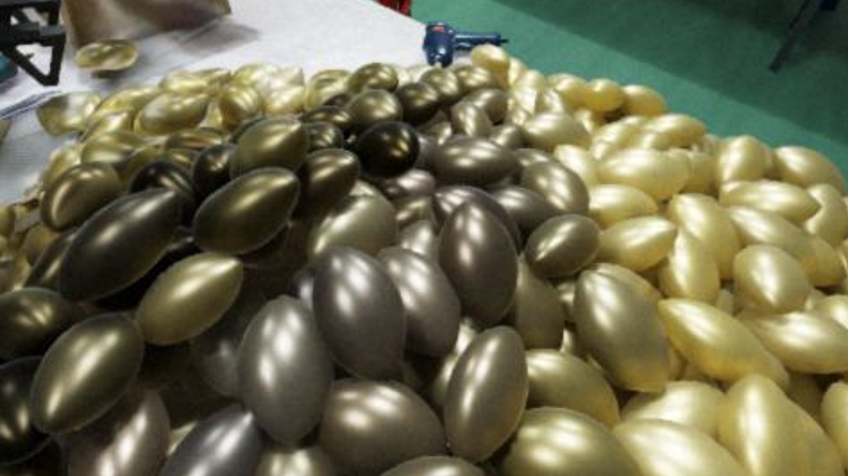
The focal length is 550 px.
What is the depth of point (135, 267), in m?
0.306
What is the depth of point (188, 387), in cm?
36.6
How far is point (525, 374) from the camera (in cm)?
31.8
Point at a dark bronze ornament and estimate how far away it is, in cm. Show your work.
Location: (127, 233)
Edge pixels: (96, 214), (142, 275)
Size in pixels = sqrt((142 - 96)^2 + (275 - 214)^2) = 76 px
True size ≈ 4.3 cm
Depth = focal length * true size / size in pixels = 550 * 4.3 / 76 = 31.1 cm
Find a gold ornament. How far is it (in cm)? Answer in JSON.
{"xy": [174, 113], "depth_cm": 52.8}
